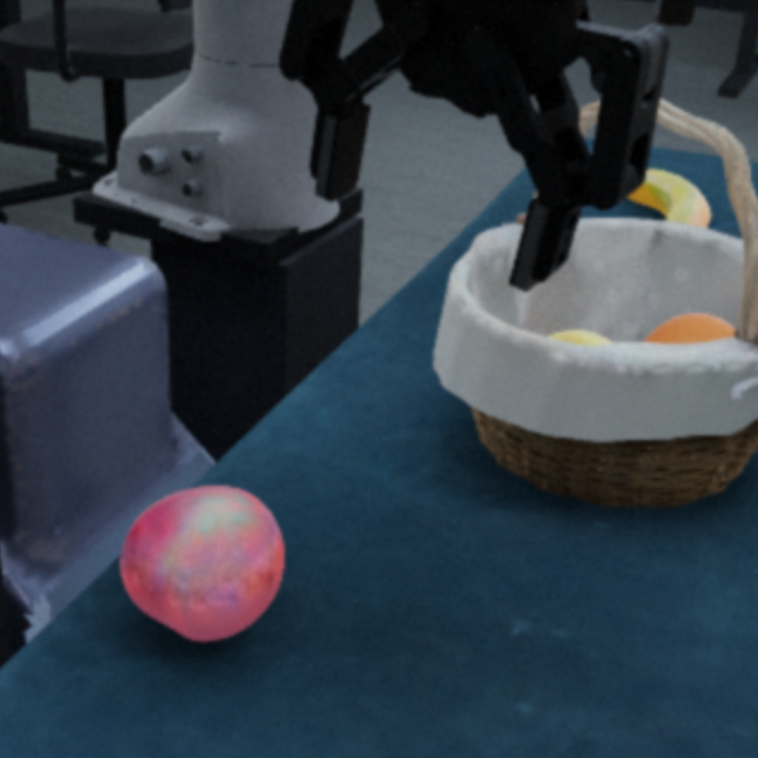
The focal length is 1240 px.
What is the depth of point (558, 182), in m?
0.438
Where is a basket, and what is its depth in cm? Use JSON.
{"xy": [565, 398], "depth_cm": 65.7}
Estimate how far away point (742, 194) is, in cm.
64.6
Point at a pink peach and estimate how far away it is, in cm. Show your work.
Position in the image: (211, 536)
Edges: (149, 616), (262, 503)
Span in pixels = √((262 - 149)² + (616 - 503)²) = 160 px
Physical span ≈ 7.6 cm
Depth = focal length · physical span / span in pixels = 1240 · 7.6 / 160 = 58.9 cm
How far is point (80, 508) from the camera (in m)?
0.925
